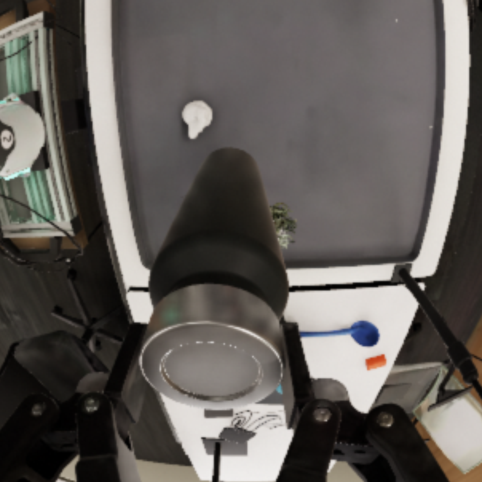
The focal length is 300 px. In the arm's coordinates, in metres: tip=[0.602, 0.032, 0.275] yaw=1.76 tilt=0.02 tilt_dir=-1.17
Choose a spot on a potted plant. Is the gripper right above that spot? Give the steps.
Potted plant: at (283, 221)
Going straight down, the gripper lands at: (233, 176)
Offset right in the picture ≈ 0.074 m
Offset up in the picture ≈ -0.095 m
Picture right, in the arm's axes = (cos(yaw), sin(yaw)) = (cos(1.76), sin(1.76)) = (-0.188, 0.982)
Picture up, in the arm's axes = (-sin(yaw), cos(yaw)) = (-0.982, -0.188)
Move = offset right × picture right + offset up × picture up = 0.074 × (-0.188, 0.982) + (-0.095) × (-0.982, -0.188) = (0.079, 0.091) m
Goal = tip + move = (0.602, 0.032) + (0.079, 0.091) = (0.681, 0.123) m
Distance to move = √(0.079² + 0.091²) = 0.121 m
Lined up (within 0.02 m)? 0.121 ≥ 0.02, so no
